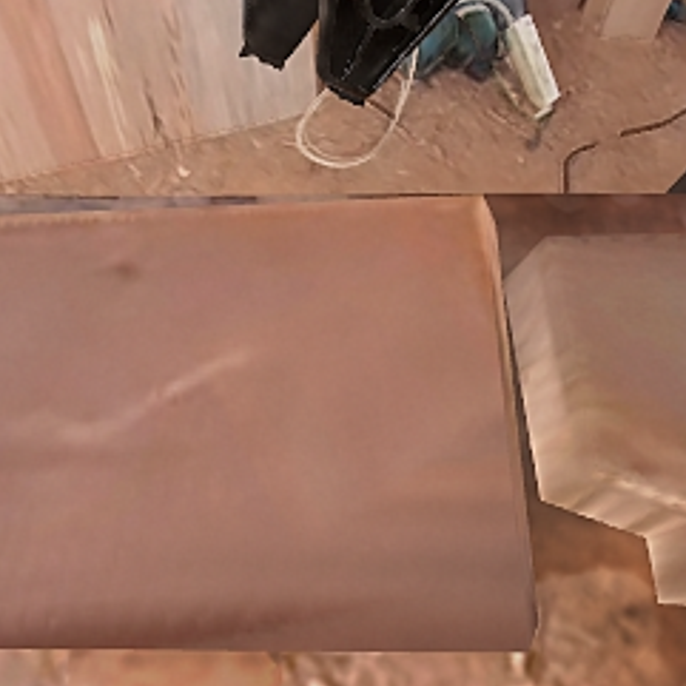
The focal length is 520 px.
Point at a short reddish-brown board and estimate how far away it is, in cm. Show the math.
Location: (231, 459)
Edges: (49, 214), (49, 648)
Size in the image = 648 - 214 = 434 px
True size: about 13.0 cm
Depth = focal length * true size / size in the image = 520 * 13.0 / 434 = 15.6 cm
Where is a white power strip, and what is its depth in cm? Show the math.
Location: (533, 92)
Edges: (514, 23), (546, 108)
Size in the image = sqrt((546 - 514)^2 + (108 - 23)^2) = 91 px
True size: about 15.2 cm
Depth = focal length * true size / size in the image = 520 * 15.2 / 91 = 86.9 cm
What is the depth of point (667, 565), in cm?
15.1
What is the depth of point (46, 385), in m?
0.151
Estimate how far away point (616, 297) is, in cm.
16.5
